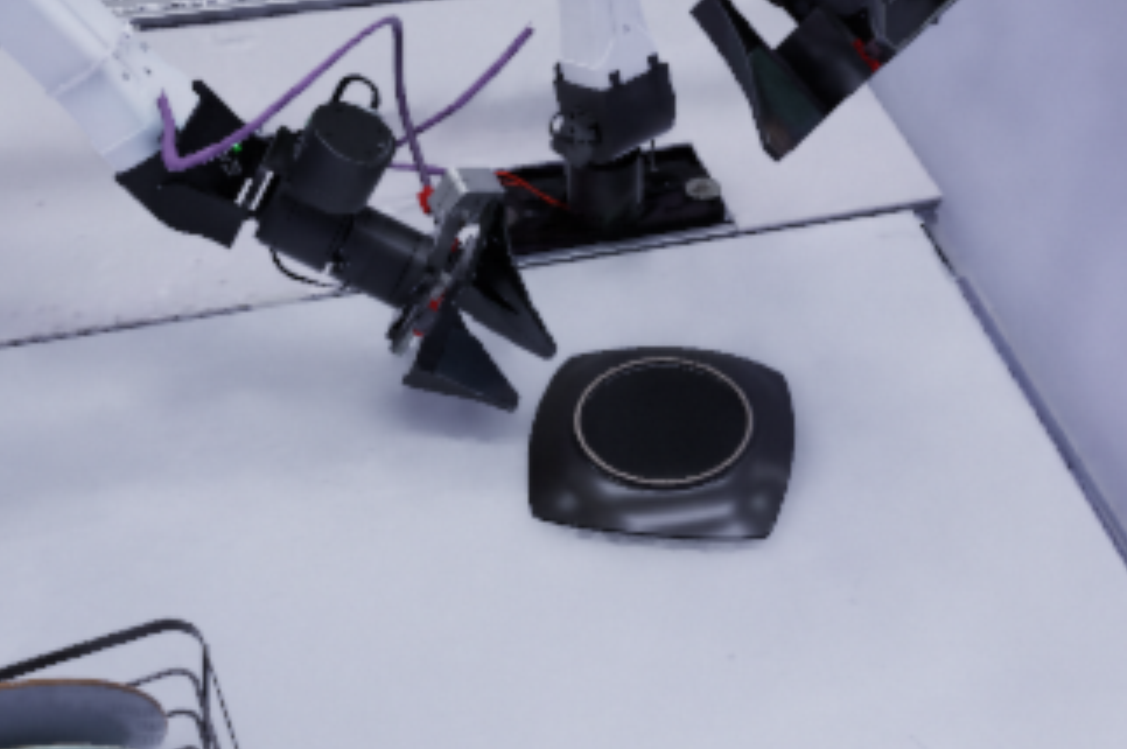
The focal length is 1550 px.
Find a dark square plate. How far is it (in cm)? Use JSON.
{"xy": [600, 439], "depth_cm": 109.7}
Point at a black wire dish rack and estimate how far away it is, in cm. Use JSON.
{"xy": [176, 624], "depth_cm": 85.1}
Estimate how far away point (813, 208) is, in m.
1.35
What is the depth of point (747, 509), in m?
1.07
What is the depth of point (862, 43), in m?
0.90
